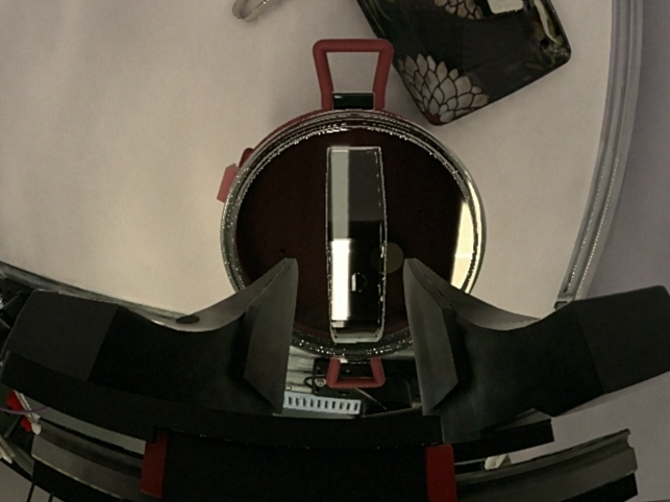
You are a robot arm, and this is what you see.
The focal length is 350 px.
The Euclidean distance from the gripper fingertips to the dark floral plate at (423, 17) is 28 cm.
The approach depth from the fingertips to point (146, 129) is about 22 cm.
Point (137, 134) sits 34 cm from the gripper's fingertips.
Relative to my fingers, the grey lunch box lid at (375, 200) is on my right.
